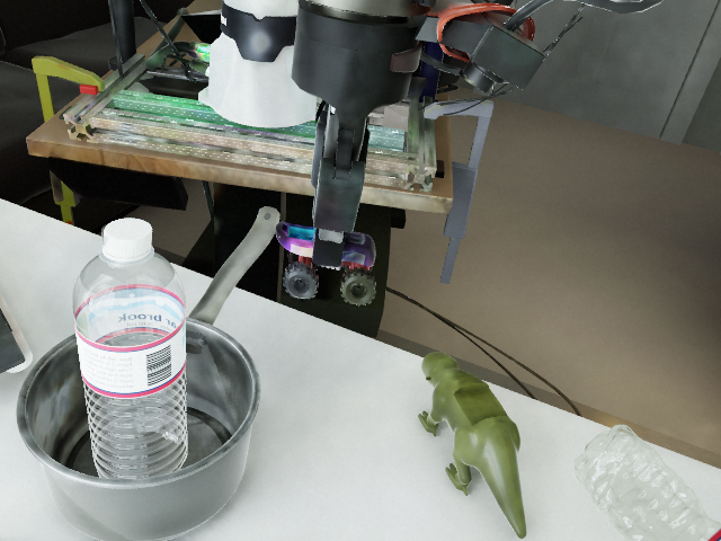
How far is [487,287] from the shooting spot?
2.042 meters

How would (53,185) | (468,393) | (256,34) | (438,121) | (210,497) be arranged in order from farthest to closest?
(438,121)
(53,185)
(256,34)
(468,393)
(210,497)

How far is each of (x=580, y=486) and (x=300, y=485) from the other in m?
0.221

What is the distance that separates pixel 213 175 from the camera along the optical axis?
868 millimetres

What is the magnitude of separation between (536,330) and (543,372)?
180 mm

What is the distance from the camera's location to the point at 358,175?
1.245ft

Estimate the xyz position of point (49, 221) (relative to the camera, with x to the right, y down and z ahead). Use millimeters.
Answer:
(-349, -55, 702)

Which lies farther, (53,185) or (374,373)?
(53,185)

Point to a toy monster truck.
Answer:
(295,242)

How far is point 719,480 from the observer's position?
531 millimetres

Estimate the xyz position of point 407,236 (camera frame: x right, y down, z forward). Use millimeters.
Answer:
(164, -121, 2237)

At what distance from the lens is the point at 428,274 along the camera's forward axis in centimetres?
205.9

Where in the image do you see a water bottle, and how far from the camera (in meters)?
[121,405], 0.377 meters

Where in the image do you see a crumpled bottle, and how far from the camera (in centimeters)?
[637, 467], 47.9 centimeters

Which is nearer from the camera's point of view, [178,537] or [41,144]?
[178,537]

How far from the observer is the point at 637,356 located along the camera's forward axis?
1860mm

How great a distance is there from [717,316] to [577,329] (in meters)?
0.528

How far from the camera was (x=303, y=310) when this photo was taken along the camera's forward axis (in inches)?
57.22

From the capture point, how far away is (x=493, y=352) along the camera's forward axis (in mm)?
1787

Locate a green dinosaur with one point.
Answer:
(475,420)

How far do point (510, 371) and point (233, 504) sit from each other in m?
1.380
